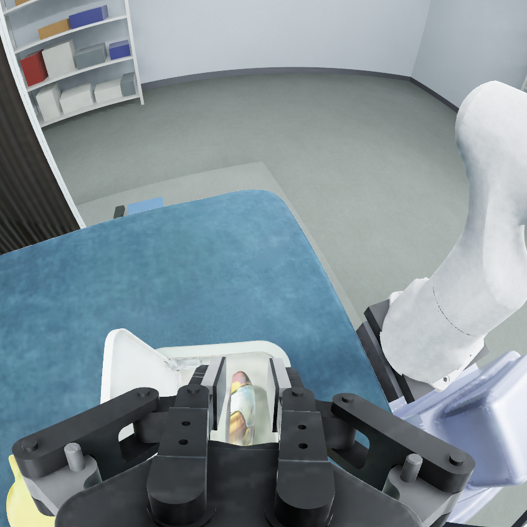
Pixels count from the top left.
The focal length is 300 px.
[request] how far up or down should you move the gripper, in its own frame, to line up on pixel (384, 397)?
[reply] Down: 15.5 centimeters.
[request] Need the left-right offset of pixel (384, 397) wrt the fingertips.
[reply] Right: 20.6 centimeters.
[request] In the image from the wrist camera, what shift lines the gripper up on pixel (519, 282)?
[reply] Right: 27.9 centimeters; up: 4.0 centimeters.
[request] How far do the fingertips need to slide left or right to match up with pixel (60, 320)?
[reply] Left: 32.9 centimeters.
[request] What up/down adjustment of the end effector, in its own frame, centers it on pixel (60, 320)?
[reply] Down: 5.6 centimeters.
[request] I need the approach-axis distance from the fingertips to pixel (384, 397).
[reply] 24.2 centimeters.
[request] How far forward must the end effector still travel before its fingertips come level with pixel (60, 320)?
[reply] 30.0 centimeters.
